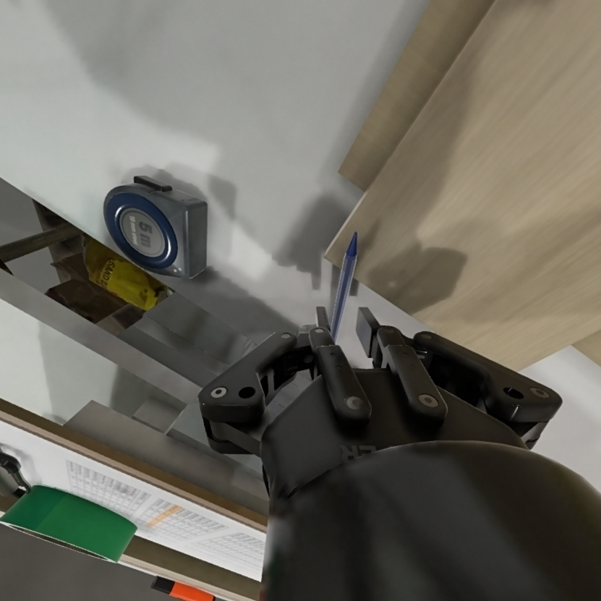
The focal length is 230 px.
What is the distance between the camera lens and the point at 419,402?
0.224 feet

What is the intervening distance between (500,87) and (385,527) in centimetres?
15.7

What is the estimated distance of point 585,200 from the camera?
0.110 metres

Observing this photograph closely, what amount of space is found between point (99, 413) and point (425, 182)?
0.693ft

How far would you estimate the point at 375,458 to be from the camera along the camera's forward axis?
0.037m

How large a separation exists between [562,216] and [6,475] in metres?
0.374

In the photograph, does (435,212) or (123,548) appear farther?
(123,548)

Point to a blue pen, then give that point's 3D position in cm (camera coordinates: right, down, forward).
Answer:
[350, 256], at (3.1, -2.3, 13.6)

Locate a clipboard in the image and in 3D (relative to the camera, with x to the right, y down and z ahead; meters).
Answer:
[9,432], at (-0.139, 0.066, 0.107)

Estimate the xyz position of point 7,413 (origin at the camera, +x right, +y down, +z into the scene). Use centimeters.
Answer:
(-12.5, 5.1, 9.6)

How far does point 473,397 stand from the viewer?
10.1cm

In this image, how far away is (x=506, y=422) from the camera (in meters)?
0.075

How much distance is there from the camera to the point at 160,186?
17.0 cm

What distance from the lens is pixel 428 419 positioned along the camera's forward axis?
0.213ft

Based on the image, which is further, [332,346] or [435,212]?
[435,212]

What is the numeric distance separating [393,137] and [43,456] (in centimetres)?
25.7

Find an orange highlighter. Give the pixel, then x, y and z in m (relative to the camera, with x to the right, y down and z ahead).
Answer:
[176,589], at (-0.217, 0.520, 0.353)

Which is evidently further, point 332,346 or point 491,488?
point 332,346

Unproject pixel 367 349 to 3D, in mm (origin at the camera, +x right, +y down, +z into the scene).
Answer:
(44, 34, 140)

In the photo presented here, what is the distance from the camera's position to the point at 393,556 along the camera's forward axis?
25 millimetres

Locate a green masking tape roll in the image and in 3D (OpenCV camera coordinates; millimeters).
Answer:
(68, 513), at (-165, 156, 152)
